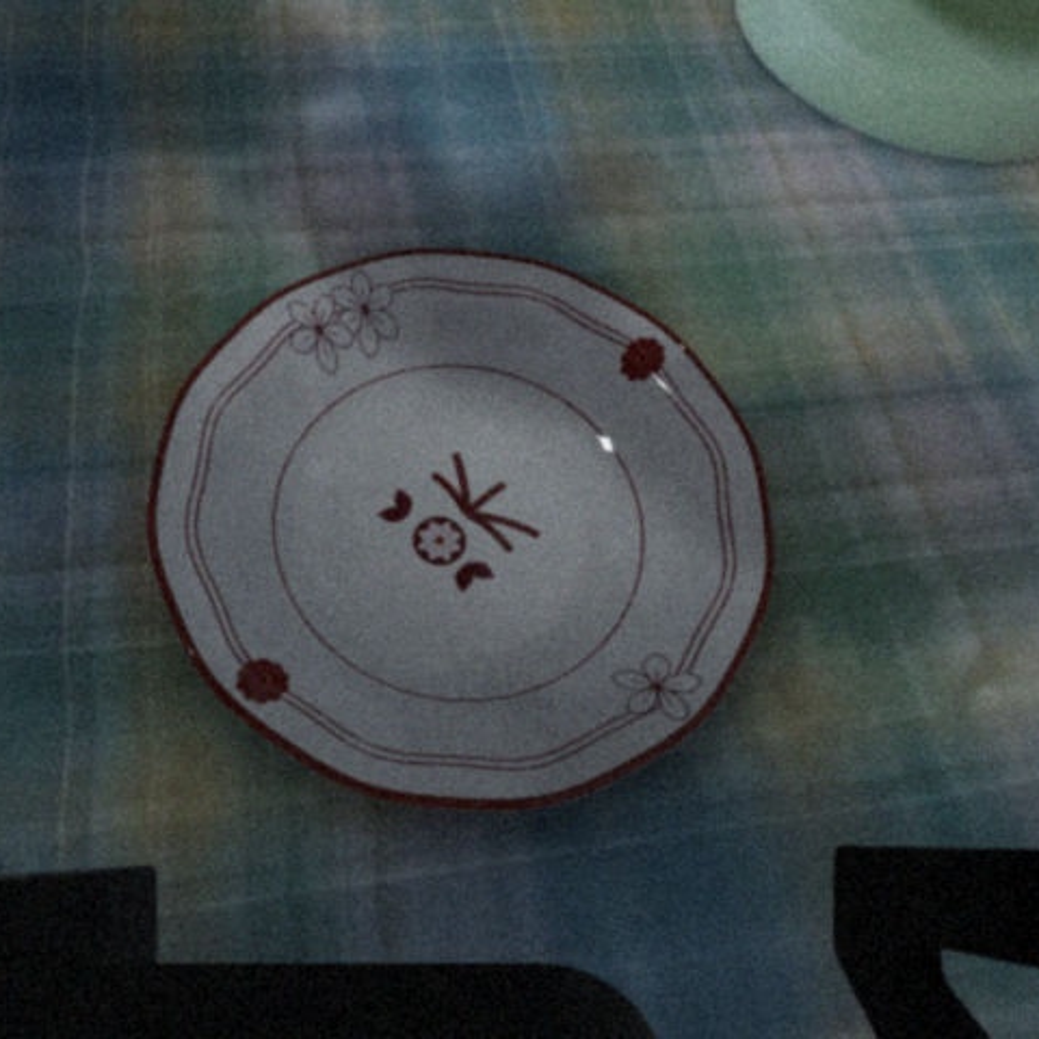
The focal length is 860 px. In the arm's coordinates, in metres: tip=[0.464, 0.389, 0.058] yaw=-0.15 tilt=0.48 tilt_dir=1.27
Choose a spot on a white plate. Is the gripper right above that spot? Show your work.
White plate: at (401, 444)
Going straight down, the gripper lands at: (426, 924)
Offset right in the image ≈ -0.010 m
Offset up in the image ≈ 0.146 m
Image right, in the arm's axes = (cos(yaw), sin(yaw)) = (cos(-0.15), sin(-0.15)) = (0.989, -0.149)
Image up, in the arm's axes = (-sin(yaw), cos(yaw)) = (0.149, 0.989)
Move = offset right · image right + offset up · image up = -0.010 · (0.989, -0.149) + 0.146 · (0.149, 0.989) = (0.012, 0.146) m
Target = tip + move = (0.464, 0.389) + (0.012, 0.146) = (0.476, 0.535) m
Length of the move = √(0.012² + 0.146²) = 0.146 m
Lined up (within 0.02 m)? 0.146 ≥ 0.02, so no
